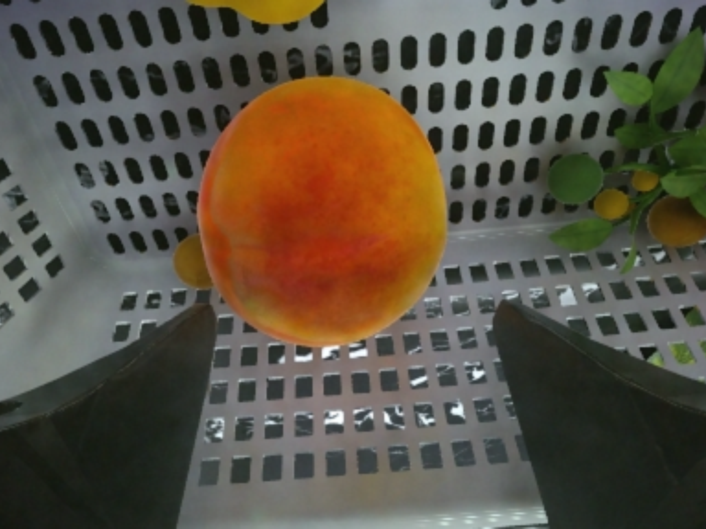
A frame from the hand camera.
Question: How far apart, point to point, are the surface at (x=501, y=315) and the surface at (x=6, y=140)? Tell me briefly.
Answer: ~17.4 cm

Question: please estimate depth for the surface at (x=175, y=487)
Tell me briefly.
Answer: Around 11.8 cm.

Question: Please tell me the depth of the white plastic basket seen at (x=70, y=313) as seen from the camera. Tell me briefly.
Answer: 19.0 cm, roughly.

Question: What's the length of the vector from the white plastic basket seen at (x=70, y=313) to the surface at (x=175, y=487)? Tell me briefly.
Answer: Looks like 10.6 cm.

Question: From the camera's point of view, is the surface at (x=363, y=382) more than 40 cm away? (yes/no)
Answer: no

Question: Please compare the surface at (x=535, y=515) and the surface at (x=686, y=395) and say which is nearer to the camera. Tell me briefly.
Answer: The surface at (x=686, y=395).

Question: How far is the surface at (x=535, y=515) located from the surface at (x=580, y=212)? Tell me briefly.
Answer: Roughly 11.8 cm in a straight line.

